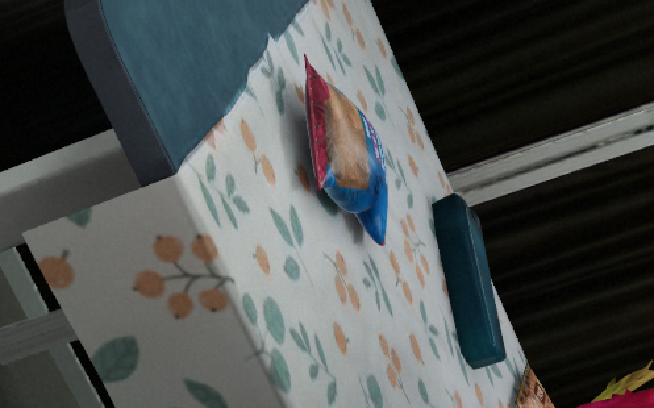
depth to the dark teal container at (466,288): 1.57 metres.
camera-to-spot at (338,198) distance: 1.29 metres.
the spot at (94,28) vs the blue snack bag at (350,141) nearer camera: The spot at (94,28).
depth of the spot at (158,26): 1.09 metres.
